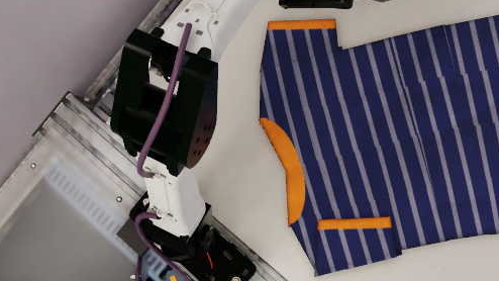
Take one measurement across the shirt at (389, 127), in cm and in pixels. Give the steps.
Physical size ~ 31.4 cm
Edges: (387, 38), (394, 257)
Apparent size = sqrt((394 - 387)**2 + (257 - 38)**2) = 219 px
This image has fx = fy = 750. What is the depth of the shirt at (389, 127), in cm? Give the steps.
Depth = focal length * physical size / apparent size = 750 * 31.4 / 219 = 107.5 cm
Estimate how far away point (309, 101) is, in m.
1.11
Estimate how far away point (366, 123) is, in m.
1.08
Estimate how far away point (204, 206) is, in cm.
95.2
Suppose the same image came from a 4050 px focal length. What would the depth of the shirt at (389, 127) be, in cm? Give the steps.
Depth = focal length * physical size / apparent size = 4050 * 31.4 / 219 = 580.7 cm
